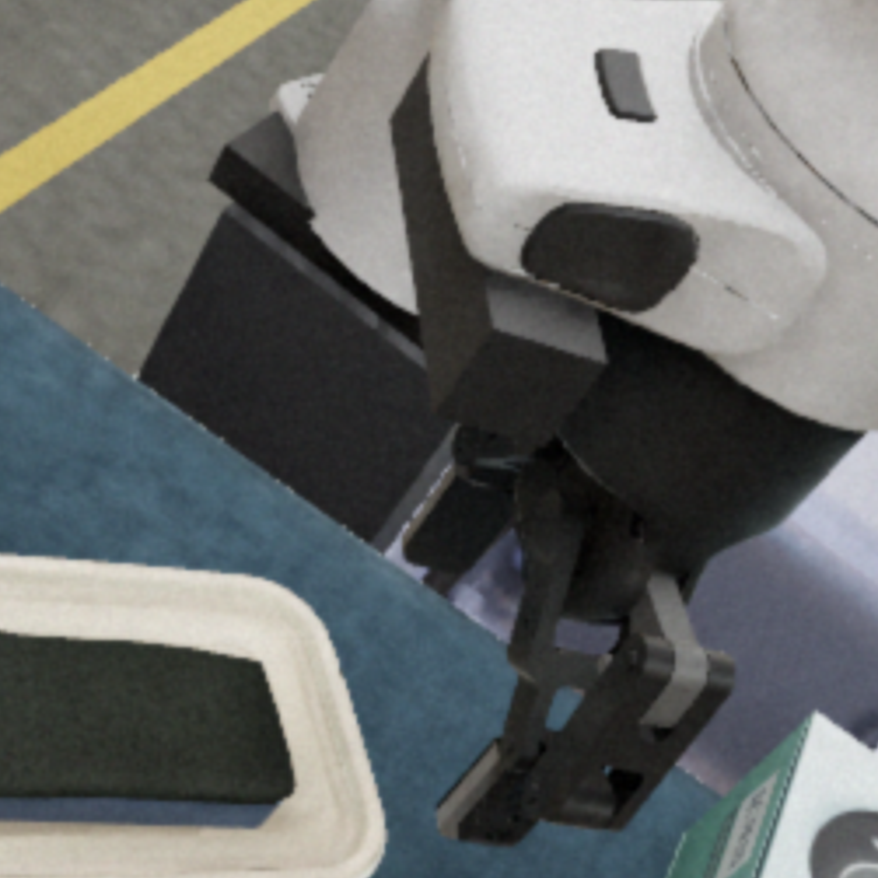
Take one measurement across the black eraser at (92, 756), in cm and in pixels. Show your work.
True span ≈ 5.6 cm
Endpoints: (89, 821), (99, 640)
Span in pixels = √((99 - 89)² + (821 - 640)²) = 181 px
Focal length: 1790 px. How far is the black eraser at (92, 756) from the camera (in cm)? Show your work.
Depth = focal length · true span / span in pixels = 1790 · 5.6 / 181 = 55.4 cm
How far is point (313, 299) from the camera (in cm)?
82.3
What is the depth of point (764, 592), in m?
0.90
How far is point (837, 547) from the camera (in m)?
0.88
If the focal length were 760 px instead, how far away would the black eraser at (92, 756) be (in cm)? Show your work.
Depth = focal length · true span / span in pixels = 760 · 5.6 / 181 = 23.5 cm
